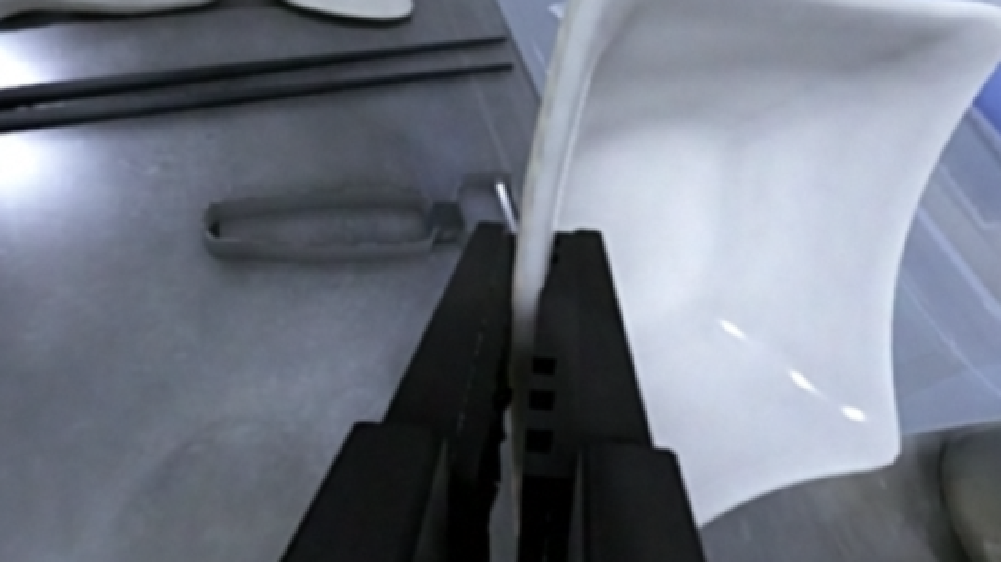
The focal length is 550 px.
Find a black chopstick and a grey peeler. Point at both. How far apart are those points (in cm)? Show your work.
Black chopstick: pixel (39, 116), depth ≈ 20.3 cm
Grey peeler: pixel (452, 224), depth ≈ 24.2 cm
Offset across the image ≈ 15.3 cm
Depth offset = 24.2 − 20.3 = 3.9 cm
Total distance = √(offset across the image² + depth offset²) = √(15.3² + 3.9²) = 15.8 cm
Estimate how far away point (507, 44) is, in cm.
35.9
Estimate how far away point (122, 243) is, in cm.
19.7
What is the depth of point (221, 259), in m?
0.208
